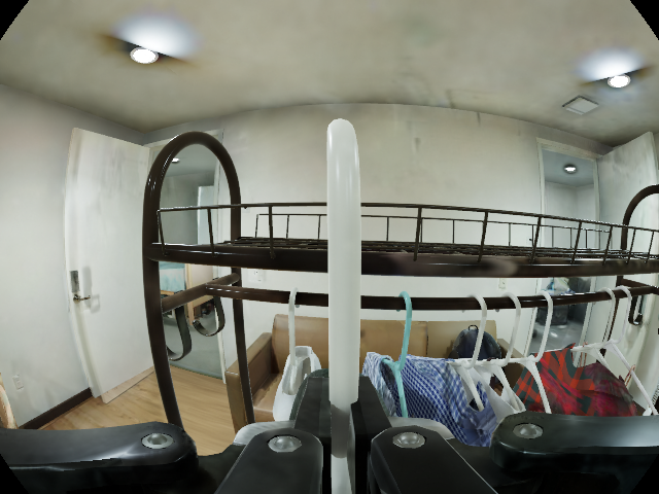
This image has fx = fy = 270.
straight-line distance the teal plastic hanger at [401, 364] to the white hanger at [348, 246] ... 0.292 m
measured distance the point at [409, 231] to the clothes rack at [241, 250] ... 1.890 m
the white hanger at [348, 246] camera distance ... 0.052 m
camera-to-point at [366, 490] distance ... 0.037 m
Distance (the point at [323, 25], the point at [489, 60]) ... 0.965 m
